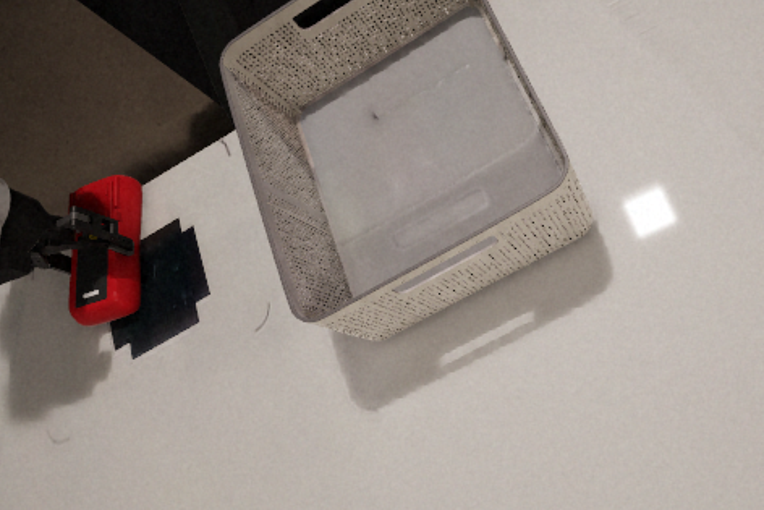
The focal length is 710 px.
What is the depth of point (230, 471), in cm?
79.8
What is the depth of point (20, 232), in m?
0.786
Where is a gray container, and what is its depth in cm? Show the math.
Location: (455, 148)
Opposite edges: (257, 202), (520, 65)
Span in the image = sqrt((520 - 257)**2 + (202 - 65)**2) = 297 px
Physical span ~ 32.8 cm
Depth = focal length * physical span / span in the image = 710 * 32.8 / 297 = 78.4 cm
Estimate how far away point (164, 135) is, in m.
2.077
